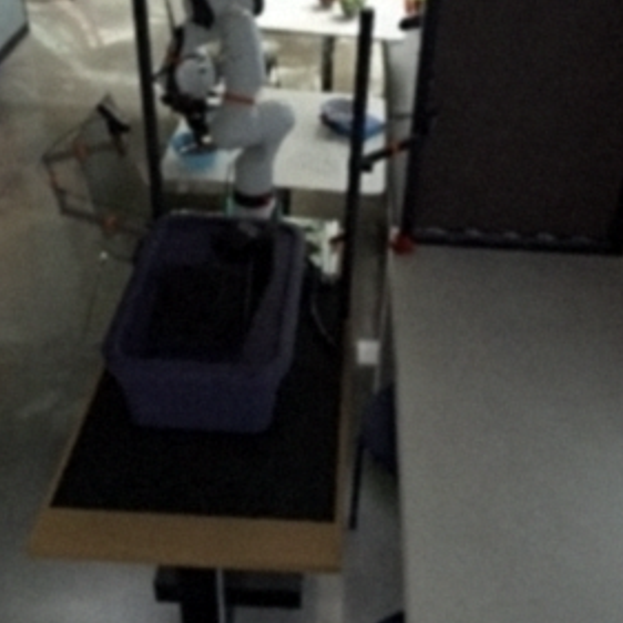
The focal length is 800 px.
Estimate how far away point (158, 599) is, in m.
2.190
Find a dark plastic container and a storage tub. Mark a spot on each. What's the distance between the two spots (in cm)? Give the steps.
Dark plastic container: pixel (127, 358), depth ≈ 166.6 cm
Storage tub: pixel (242, 406), depth ≈ 175.4 cm
Offset across the image ≈ 25.3 cm
Depth offset = 175.4 - 166.6 = 8.8 cm
Distance = √(offset across the image² + depth offset²) = √(25.3² + 8.8²) = 26.8 cm
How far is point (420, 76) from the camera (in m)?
1.992
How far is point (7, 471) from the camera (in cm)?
257.7
